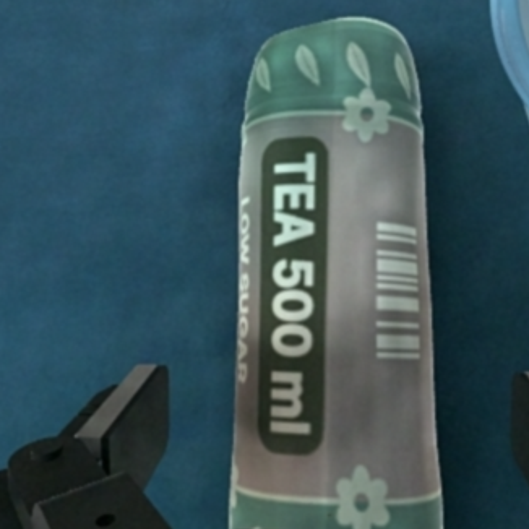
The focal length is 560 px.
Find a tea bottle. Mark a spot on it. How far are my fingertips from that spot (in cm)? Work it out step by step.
Where the fingertips would meet: pixel (338, 394), depth ~ 14.5 cm
Tea bottle: pixel (372, 372), depth ~ 14.6 cm
Forward = object depth - fingertip depth = 14.6 - 14.5 = 0.1 cm
Right of the fingertips ~ 0.9 cm
Down from the fingertips ~ -0.6 cm
Total distance = sqrt(forward**2 + right**2 + down**2) = sqrt(0.1**2 + 0.9**2 + (-0.6)**2) = 1.1 cm
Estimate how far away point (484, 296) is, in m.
0.201
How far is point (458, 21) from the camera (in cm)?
23.5
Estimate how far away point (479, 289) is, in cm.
20.2
